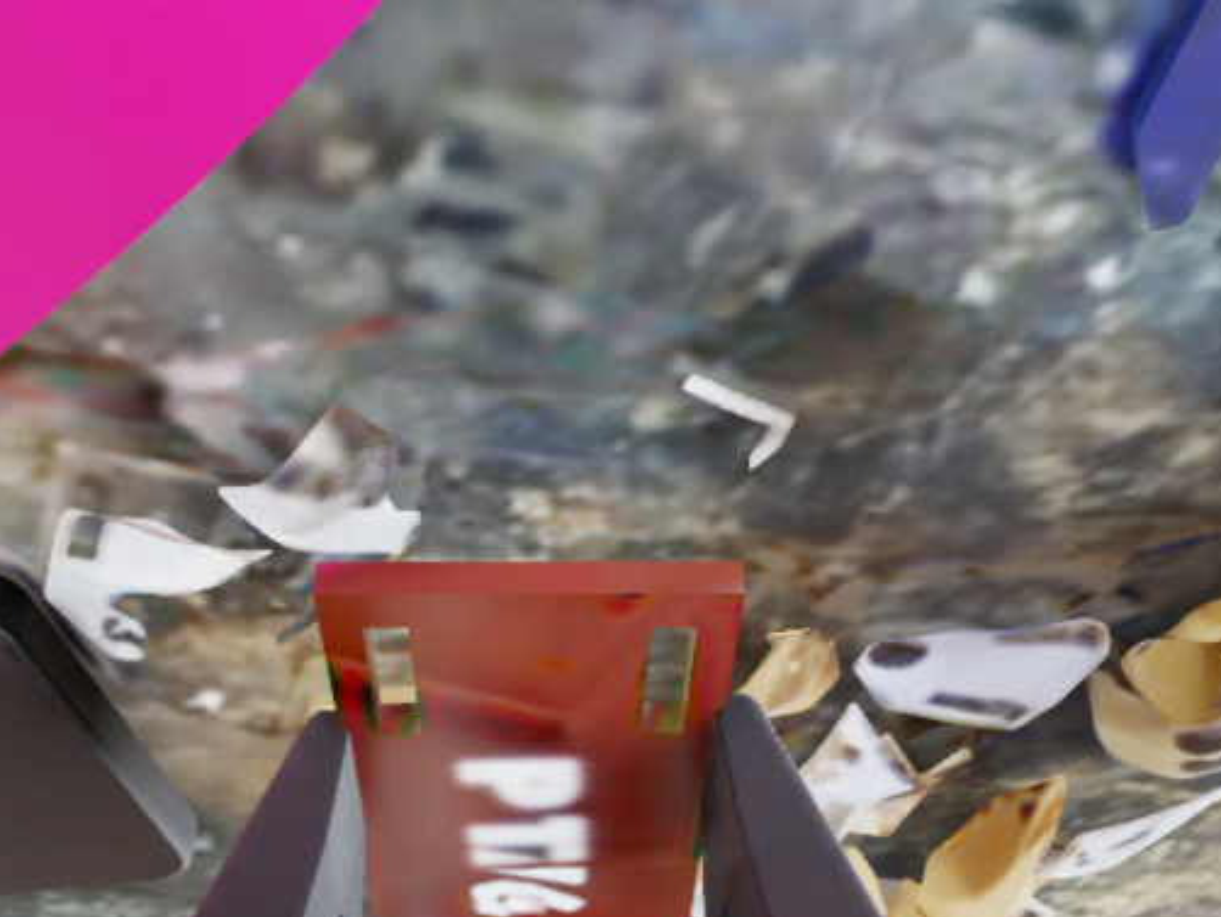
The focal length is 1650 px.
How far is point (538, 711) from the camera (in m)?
0.121
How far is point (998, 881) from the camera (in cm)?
25.1
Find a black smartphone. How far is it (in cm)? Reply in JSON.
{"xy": [25, 791], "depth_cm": 24.8}
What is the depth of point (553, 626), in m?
0.112
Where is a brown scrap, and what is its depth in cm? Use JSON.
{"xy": [1020, 820], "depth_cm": 25.0}
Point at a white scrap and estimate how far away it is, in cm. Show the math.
Location: (952, 684)
Endpoints: (870, 691), (1096, 668)
Span in pixels = √((1096 − 870)² + (691 − 668)²) = 227 px
Physical span ≈ 3.0 cm
Distance from the camera = focal length × physical span ÷ span in pixels = 1650 × 3.0 ÷ 227 = 21.8 cm
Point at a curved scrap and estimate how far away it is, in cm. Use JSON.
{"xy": [344, 453], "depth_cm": 18.8}
